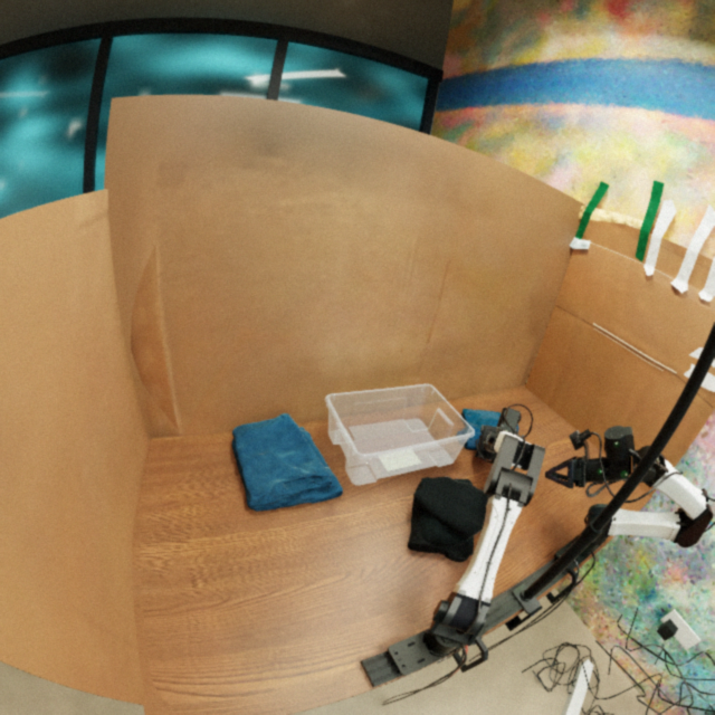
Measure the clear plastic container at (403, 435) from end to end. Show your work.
Physical span: about 42.2 cm
Opposite edges: (331, 440), (471, 426)
Span in the image = sqrt((471 - 331)^2 + (440 - 426)^2) = 141 px
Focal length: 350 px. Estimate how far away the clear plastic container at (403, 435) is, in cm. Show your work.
Distance = focal length * physical span / span in the image = 350 * 42.2 / 141 = 104.8 cm
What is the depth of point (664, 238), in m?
0.871
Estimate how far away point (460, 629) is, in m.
0.451
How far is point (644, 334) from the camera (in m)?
0.983
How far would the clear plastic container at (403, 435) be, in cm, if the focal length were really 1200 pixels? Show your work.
Distance = focal length * physical span / span in the image = 1200 * 42.2 / 141 = 359.1 cm
